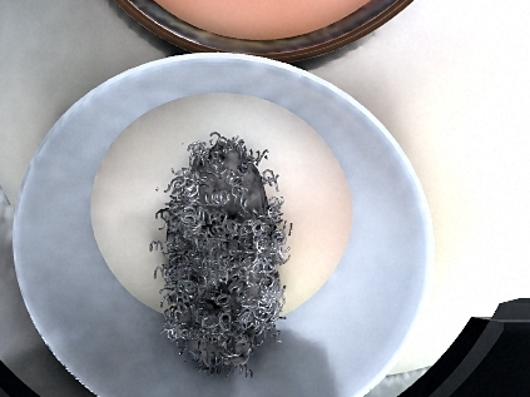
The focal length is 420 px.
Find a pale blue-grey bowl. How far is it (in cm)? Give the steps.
Location: (397, 257)
Opposite edges: (12, 246), (434, 246)
Apparent size = 434 - 12 = 422 px
Physical size ≈ 14.1 cm
Distance from the camera = focal length · physical size / apparent size = 420 · 14.1 / 422 = 14.0 cm
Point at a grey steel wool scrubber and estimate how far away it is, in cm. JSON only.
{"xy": [224, 307], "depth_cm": 15.8}
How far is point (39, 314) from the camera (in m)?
0.15
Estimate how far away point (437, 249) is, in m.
0.17
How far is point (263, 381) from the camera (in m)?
0.17
